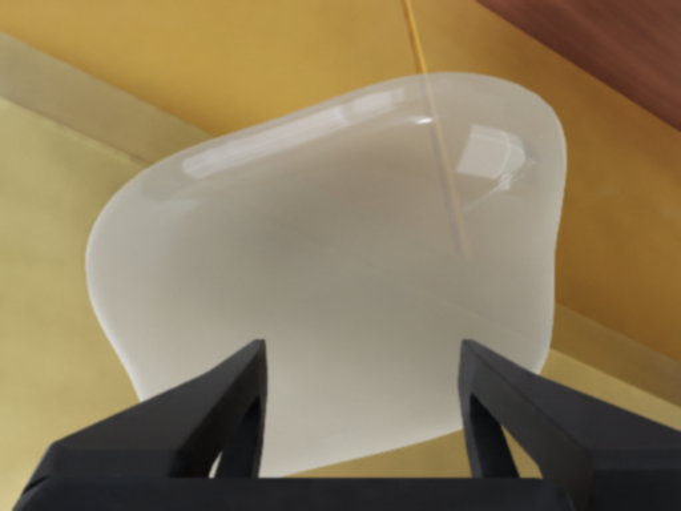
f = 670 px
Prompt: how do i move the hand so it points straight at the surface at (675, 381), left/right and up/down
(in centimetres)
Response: right 10.4 cm / down 3.6 cm

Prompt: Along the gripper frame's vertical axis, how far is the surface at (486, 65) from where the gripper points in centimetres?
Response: up 1.7 cm

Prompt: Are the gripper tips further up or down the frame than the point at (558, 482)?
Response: up

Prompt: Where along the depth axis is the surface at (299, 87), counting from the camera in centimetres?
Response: 26.7 cm

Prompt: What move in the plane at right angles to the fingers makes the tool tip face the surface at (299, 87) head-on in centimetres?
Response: left 2.2 cm / up 4.1 cm

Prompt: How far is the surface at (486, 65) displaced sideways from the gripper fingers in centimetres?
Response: right 9.0 cm

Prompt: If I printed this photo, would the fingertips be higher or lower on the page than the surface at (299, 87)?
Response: lower

